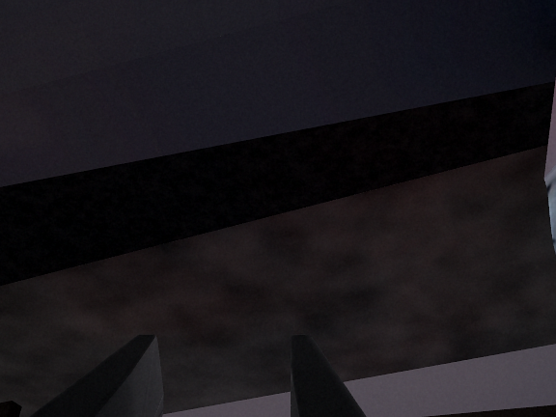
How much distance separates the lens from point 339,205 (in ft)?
4.213

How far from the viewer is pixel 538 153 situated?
3.866ft

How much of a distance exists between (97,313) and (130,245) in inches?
11.81

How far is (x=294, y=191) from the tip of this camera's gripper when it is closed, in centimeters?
115.6

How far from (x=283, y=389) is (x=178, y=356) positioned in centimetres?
35.3

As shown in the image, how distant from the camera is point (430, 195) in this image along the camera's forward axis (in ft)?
4.142

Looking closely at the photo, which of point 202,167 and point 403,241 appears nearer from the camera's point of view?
point 202,167

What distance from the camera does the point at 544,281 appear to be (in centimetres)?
148.0

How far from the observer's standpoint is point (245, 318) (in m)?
1.597

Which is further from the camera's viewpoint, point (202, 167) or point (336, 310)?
point (336, 310)

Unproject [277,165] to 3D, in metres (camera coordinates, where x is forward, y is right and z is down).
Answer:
(1.201, -0.001, -0.082)

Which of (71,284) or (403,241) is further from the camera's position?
(71,284)

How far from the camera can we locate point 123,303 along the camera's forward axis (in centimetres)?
154.9

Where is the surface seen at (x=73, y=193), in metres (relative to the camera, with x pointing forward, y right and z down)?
(1.259, -0.406, -0.030)

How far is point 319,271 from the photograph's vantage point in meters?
1.452

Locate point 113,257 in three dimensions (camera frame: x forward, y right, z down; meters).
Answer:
(1.413, -0.368, 0.109)

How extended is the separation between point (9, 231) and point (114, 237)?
0.721ft

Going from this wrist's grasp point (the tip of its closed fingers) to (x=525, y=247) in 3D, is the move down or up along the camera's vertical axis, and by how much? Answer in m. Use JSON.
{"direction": "down", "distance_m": 0.062}

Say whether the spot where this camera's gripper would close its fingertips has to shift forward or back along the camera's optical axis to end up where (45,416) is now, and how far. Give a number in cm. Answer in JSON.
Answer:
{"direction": "back", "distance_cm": 3.3}

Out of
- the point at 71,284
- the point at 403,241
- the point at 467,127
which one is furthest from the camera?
the point at 71,284

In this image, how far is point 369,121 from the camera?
1.119 meters

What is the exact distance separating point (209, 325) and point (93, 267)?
1.145 ft

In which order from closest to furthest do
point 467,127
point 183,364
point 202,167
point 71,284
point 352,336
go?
point 467,127 < point 202,167 < point 71,284 < point 352,336 < point 183,364

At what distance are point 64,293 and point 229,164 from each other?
0.602 metres

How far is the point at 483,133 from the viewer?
1.140 meters

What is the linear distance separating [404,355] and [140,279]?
2.500 feet

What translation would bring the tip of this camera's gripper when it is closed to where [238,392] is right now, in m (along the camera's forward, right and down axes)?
(1.803, -0.110, 0.530)
